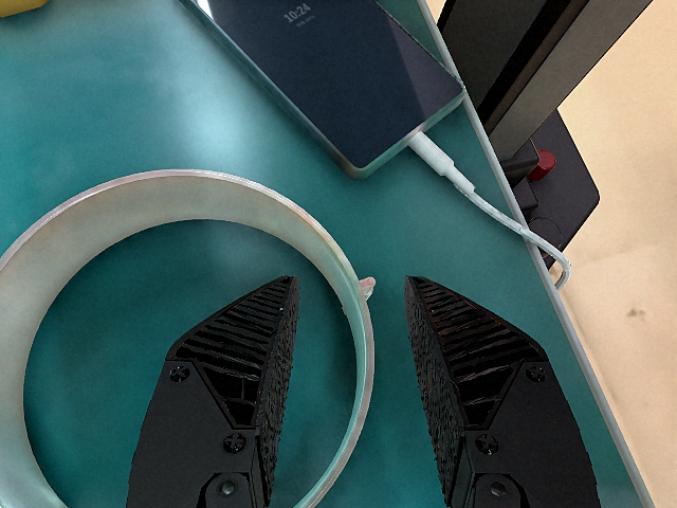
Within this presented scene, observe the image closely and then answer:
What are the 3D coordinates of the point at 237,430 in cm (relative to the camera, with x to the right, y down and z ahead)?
(-2.1, 3.6, 10.5)

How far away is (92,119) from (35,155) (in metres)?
0.028

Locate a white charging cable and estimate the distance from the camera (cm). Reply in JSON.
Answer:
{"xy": [482, 203], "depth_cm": 22.6}

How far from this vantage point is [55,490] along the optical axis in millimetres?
174

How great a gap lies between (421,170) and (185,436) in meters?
0.165

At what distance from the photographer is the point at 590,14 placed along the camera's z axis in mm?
407

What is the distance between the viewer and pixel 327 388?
0.196 m

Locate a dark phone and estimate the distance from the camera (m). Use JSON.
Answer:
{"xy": [385, 100], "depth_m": 0.231}

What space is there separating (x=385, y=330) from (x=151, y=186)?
0.342 feet

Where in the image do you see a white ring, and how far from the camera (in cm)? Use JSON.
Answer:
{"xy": [202, 192], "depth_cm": 18.0}

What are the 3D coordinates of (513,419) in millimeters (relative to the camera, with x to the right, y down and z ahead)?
(37, 35, 107)

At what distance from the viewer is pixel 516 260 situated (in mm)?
224

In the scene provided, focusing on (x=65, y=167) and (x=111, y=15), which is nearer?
(x=65, y=167)

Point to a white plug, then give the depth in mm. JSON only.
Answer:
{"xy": [432, 149], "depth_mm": 226}

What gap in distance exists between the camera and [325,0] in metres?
0.245

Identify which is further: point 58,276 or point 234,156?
point 234,156

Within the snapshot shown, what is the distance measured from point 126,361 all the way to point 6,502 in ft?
0.202

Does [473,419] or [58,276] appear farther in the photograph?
[58,276]

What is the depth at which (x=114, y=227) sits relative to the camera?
0.190 m

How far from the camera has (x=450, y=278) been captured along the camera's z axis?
217 millimetres

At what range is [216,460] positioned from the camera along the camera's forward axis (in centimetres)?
9.9
